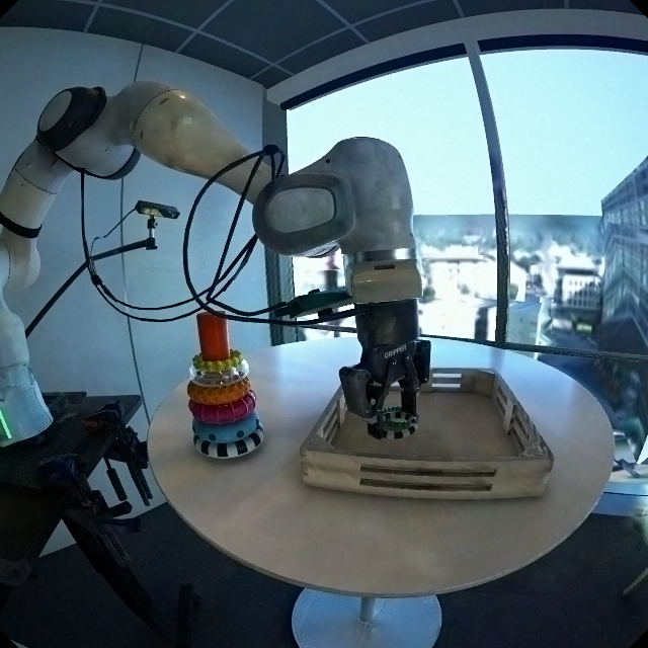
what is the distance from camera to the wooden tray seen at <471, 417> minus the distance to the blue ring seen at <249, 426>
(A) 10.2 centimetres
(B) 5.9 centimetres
B
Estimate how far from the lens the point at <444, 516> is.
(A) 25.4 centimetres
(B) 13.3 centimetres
A
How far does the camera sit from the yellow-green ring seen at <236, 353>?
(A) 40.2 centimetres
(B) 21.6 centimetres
A
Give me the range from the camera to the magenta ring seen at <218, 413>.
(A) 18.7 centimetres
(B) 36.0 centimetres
B
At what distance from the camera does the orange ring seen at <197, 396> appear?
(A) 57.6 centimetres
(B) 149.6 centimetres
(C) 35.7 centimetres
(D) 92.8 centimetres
C
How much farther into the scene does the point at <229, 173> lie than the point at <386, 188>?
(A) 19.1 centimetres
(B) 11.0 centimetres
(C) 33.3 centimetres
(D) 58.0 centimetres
B
